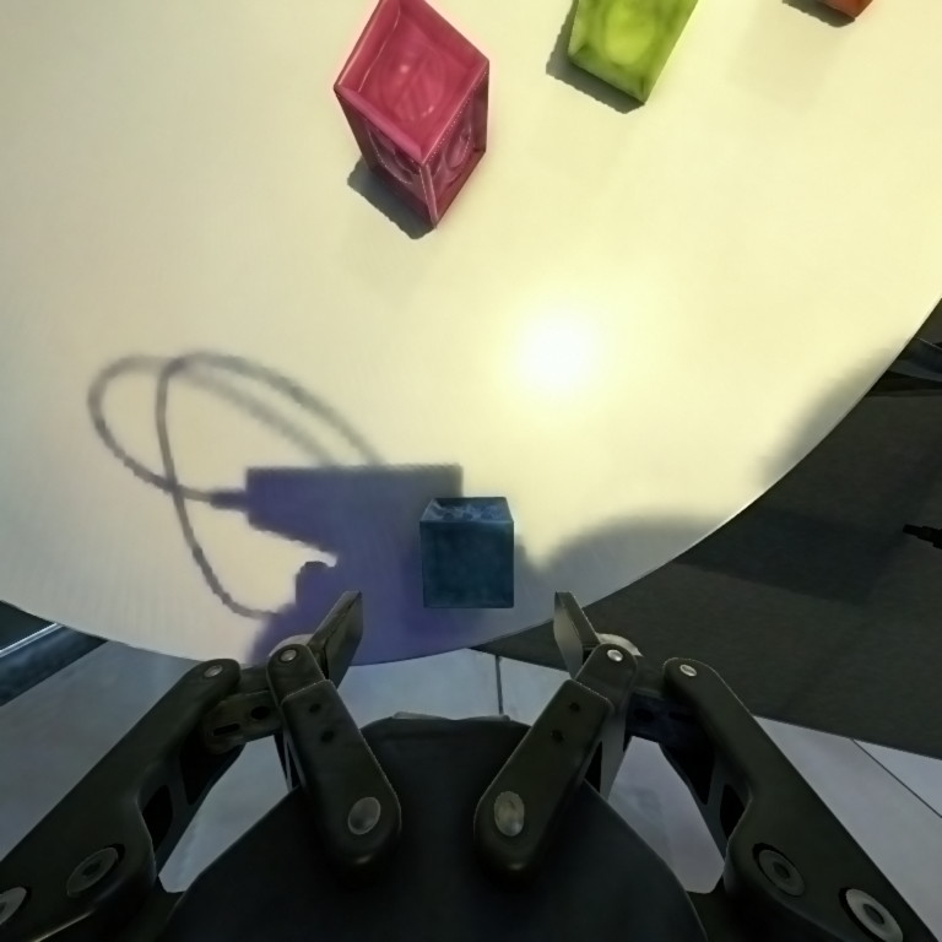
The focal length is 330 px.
Query: quick check: the pink building block near (395, 114) left or right of the tool tip
Result: It's left for the pink building block near (395, 114).
Query: the move, not forward, that aims the claw at the blue building block near (477, 550)? Round it.
Result: Move the gripper 1 cm right and 1 cm up.
Query: 6 cm forward along the gripper axis — would that still leave it short of the pink building block near (395, 114)? Return a boolean.
Result: false
Query: how far left right up down to get on the spot at pixel (149, 524)
Round it.
Result: Correction is 24 cm left and 1 cm up.
Query: Give the distance from the end effector fingertips to the spot at pixel (6, 286). Round it.
Result: 36 cm, roughly.
